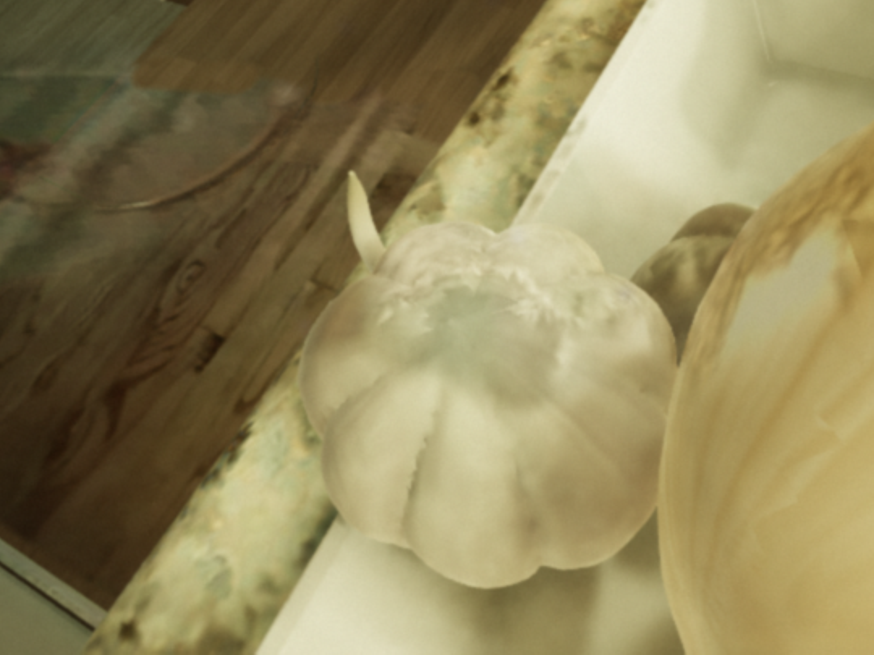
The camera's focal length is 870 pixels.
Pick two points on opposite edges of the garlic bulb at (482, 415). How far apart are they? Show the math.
True size ~ 4.6 cm
Endpoints: (441, 574), (533, 223)
Size in pixels = sqrt((533 - 441)**2 + (574 - 223)**2) = 363 px
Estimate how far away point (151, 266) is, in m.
1.41
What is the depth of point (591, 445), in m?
0.10
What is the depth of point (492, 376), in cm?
9.7
